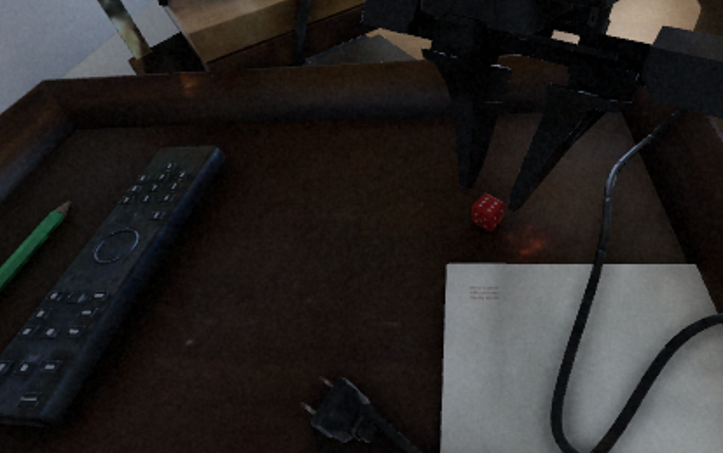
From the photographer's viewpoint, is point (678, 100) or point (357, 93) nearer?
point (678, 100)

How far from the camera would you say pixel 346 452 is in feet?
0.602

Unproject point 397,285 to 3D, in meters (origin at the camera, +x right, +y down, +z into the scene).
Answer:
(0.021, 0.030, 0.224)

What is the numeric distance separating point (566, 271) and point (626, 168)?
0.094 m

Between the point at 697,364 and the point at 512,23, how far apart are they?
0.517ft

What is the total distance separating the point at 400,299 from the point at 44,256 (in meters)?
0.224

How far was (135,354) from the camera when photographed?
237mm

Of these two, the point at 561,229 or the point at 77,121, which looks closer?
the point at 561,229

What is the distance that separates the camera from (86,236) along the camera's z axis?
0.299m

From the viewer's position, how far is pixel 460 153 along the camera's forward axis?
220 millimetres

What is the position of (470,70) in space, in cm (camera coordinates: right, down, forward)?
(5.4, -7.6, 19.0)

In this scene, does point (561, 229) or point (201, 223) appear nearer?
point (561, 229)

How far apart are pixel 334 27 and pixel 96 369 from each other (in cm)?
28.8

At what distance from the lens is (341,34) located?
1.192 feet

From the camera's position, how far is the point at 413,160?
0.922 ft

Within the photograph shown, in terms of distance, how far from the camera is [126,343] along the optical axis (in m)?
0.242

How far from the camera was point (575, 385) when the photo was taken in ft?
0.550

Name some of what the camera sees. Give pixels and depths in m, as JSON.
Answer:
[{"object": "black cable", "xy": [351, 406], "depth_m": 0.176}, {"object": "green pencil", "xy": [16, 263], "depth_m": 0.289}, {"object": "black remote control", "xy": [163, 188], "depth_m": 0.287}]
